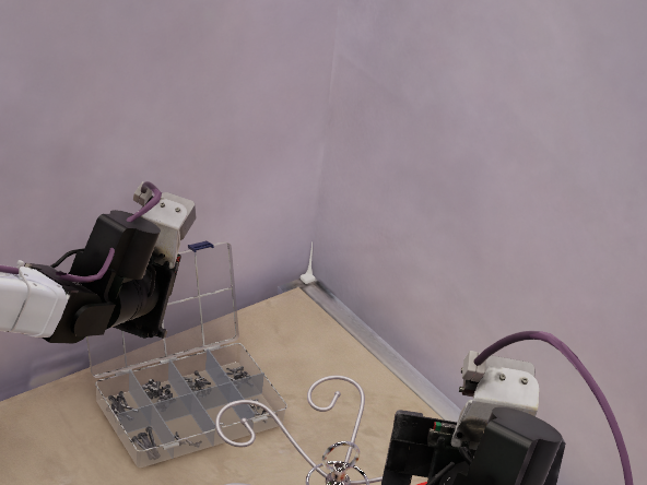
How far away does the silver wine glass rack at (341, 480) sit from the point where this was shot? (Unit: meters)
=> 1.41
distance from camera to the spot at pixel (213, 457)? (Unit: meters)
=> 1.88
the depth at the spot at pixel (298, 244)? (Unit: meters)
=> 2.17
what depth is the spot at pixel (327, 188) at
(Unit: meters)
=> 2.12
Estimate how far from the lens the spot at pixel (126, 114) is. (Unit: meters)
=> 1.85
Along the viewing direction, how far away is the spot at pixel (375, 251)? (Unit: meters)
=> 2.07
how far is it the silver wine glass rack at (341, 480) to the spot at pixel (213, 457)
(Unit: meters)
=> 0.50
